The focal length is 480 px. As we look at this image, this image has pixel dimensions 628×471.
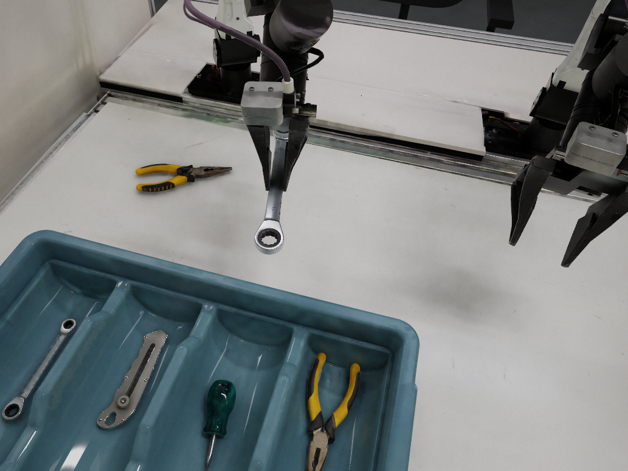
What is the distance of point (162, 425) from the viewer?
506 millimetres

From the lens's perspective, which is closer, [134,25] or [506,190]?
[506,190]

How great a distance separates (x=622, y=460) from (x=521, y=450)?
0.118 m

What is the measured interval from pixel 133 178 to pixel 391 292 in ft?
1.589

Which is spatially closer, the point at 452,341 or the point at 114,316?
the point at 114,316

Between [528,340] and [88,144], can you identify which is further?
[88,144]

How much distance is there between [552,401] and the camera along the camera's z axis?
0.620m

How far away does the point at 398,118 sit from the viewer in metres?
0.976

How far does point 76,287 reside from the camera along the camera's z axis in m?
0.654

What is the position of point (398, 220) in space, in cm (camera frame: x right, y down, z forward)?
(14.1, -2.5, 80.7)

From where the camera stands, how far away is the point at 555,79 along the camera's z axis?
2.655 feet

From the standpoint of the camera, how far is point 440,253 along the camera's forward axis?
0.766m

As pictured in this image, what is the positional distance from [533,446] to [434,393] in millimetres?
123

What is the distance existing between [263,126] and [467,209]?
1.453ft

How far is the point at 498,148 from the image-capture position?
924 millimetres

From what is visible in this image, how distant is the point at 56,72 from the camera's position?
2.870 feet

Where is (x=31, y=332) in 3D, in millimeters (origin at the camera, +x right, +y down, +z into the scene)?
(-370, 127, 610)
